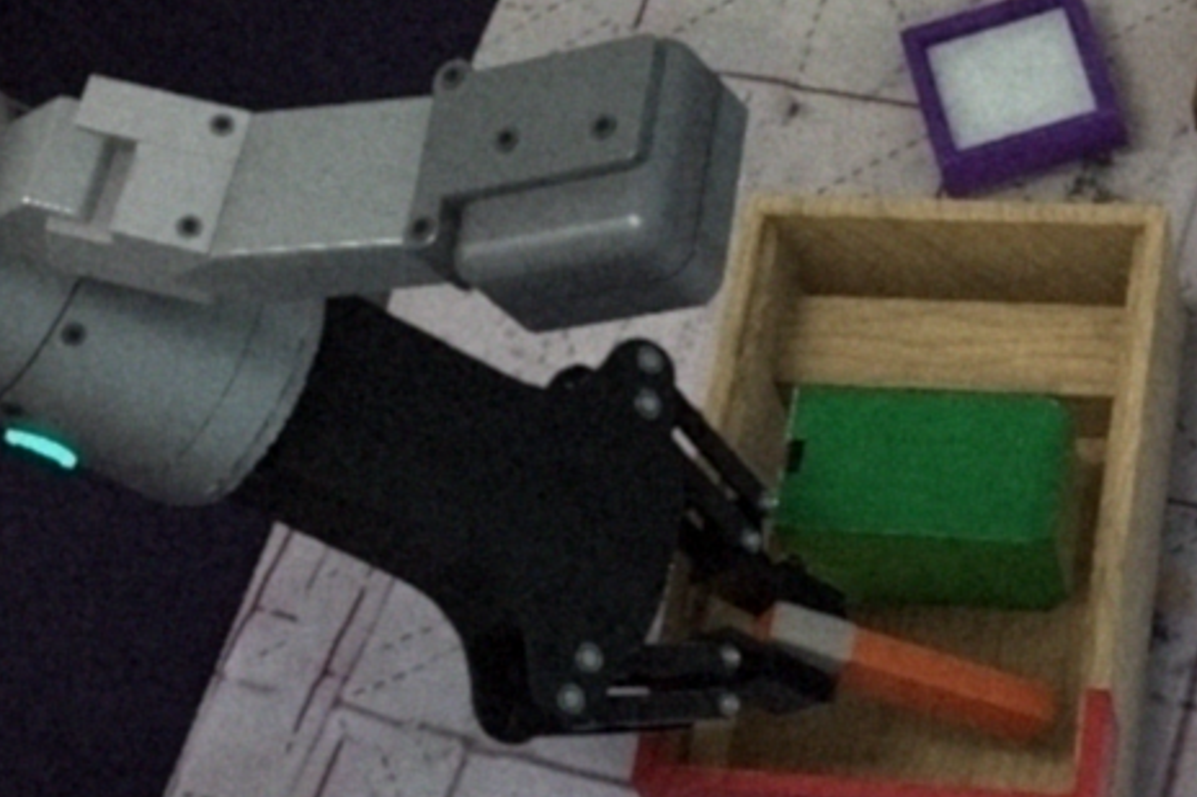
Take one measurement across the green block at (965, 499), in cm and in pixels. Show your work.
Actual span ≈ 7.3 cm
Edge pixels: (776, 488), (1080, 507)
Apparent span = √((1080 - 776)² + (507 - 488)²) = 305 px
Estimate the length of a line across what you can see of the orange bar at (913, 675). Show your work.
Actual span ≈ 7.1 cm
Edge pixels: (753, 625), (1052, 720)
Apparent span = √((1052 - 753)² + (720 - 625)²) = 314 px
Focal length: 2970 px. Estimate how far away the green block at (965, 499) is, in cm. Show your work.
Distance = focal length × actual span / apparent span = 2970 × 7.3 / 305 = 71.1 cm
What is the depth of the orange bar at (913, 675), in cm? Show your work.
Distance = focal length × actual span / apparent span = 2970 × 7.1 / 314 = 67.2 cm
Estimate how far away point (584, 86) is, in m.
0.496
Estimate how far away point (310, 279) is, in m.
0.520
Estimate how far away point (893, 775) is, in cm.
69.7
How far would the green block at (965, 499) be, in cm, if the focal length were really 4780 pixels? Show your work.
Distance = focal length × actual span / apparent span = 4780 × 7.3 / 305 = 114.4 cm
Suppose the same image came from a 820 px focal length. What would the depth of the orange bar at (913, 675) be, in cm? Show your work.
Distance = focal length × actual span / apparent span = 820 × 7.1 / 314 = 18.5 cm
